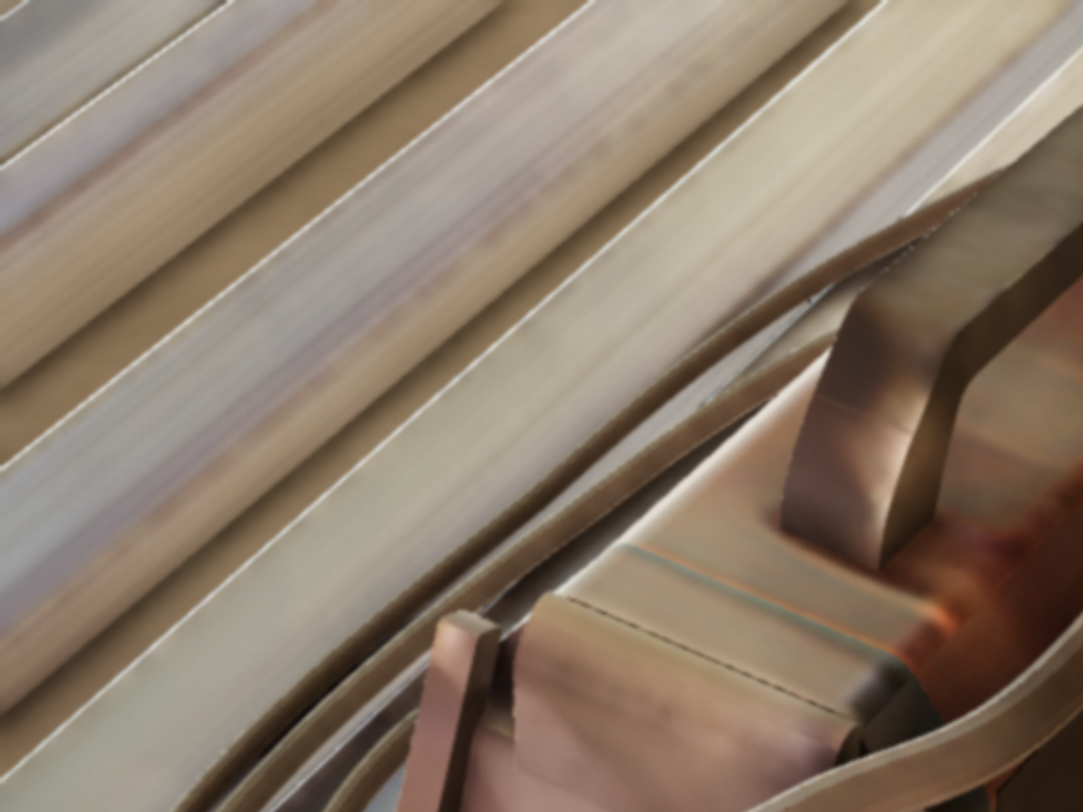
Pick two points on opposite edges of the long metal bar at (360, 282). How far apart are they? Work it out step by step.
Physical span ≈ 5.6 cm
Opposite edges: (308, 221), (423, 357)
Apparent span = sqrt((423 - 308)^2 + (357 - 221)^2) = 178 px
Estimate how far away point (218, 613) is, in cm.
117.1
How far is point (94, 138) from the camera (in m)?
1.334
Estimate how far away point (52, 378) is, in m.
1.328
